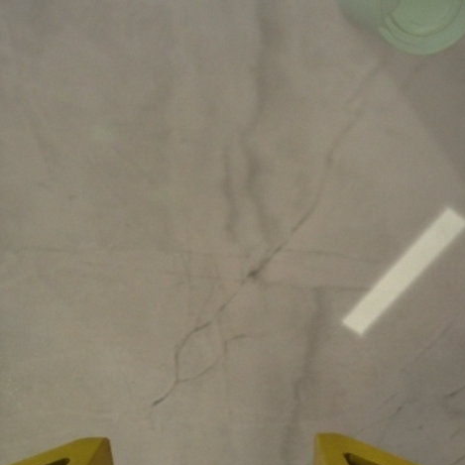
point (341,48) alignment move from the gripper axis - Right: 2.5 cm / up: 6.0 cm
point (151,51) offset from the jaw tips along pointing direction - 5.4 cm
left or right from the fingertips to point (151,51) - Left
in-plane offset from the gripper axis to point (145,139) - Left: 1.8 cm / up: 4.1 cm
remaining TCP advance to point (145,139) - 5.4 cm
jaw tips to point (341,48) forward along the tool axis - 5.4 cm
